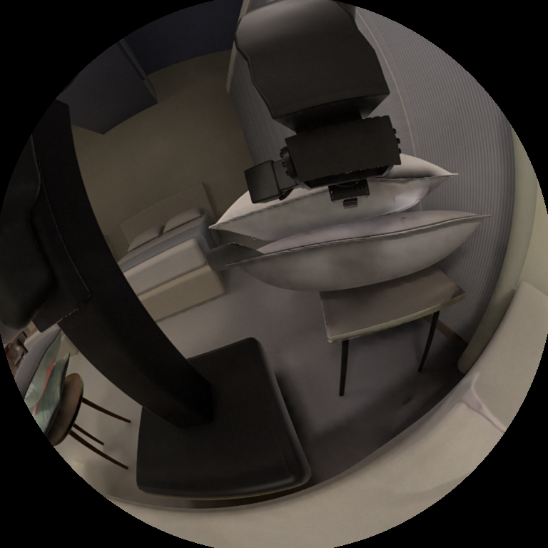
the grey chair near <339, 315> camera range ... 46.5 cm
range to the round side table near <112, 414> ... 58.2 cm
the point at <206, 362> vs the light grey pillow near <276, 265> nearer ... the light grey pillow near <276, 265>
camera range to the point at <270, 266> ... 38.7 cm
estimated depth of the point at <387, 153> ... 11.1 cm
